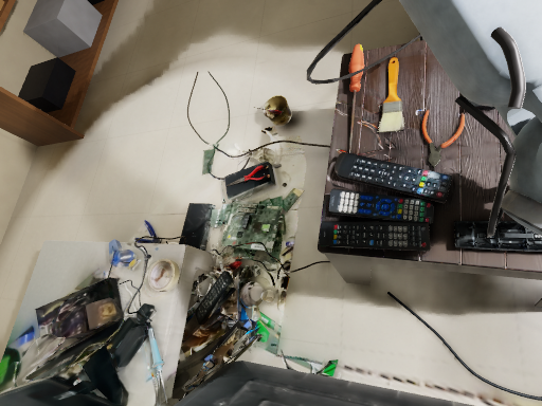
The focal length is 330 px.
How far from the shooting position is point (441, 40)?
0.240 m

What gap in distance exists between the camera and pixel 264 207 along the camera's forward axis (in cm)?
105.0

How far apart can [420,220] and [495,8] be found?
378 mm

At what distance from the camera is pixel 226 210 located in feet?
3.663

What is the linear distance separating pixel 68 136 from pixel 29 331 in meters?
0.984

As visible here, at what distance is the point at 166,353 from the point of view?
86.0 cm

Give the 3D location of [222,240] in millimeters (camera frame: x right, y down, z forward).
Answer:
(-158, 123, 1069)

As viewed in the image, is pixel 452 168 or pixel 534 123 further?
pixel 452 168

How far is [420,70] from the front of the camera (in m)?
0.637

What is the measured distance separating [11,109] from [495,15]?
1825mm

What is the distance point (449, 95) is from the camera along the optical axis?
23.49 inches

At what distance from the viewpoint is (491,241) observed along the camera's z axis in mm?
489

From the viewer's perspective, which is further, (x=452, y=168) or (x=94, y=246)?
(x=94, y=246)

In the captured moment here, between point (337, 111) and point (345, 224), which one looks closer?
point (345, 224)

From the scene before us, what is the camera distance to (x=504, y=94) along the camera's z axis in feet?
0.723

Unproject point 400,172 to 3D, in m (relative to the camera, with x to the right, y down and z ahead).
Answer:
(0.224, -0.052, 0.563)

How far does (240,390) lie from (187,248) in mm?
406

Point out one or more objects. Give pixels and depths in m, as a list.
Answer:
- black remote (210, 299): 0.961 m
- orange paint brush (392, 105): 0.625 m
- brass coloured tin (285, 117): 1.129 m
